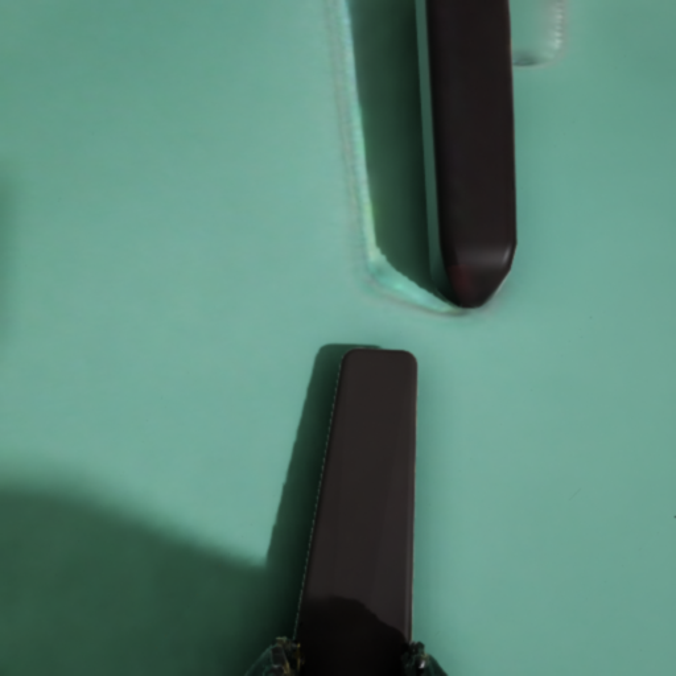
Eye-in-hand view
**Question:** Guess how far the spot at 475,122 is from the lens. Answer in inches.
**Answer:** The range from the camera to the spot at 475,122 is 5 in.

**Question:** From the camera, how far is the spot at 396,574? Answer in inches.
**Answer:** The distance between the lens and the spot at 396,574 is 4 in.

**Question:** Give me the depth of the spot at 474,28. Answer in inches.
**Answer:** From where the picture was taken, the spot at 474,28 is about 5 in away.

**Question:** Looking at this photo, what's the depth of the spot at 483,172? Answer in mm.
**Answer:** The depth of the spot at 483,172 is 121 mm.

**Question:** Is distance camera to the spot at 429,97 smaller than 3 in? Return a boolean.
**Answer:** false

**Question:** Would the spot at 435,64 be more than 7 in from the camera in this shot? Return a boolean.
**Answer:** false

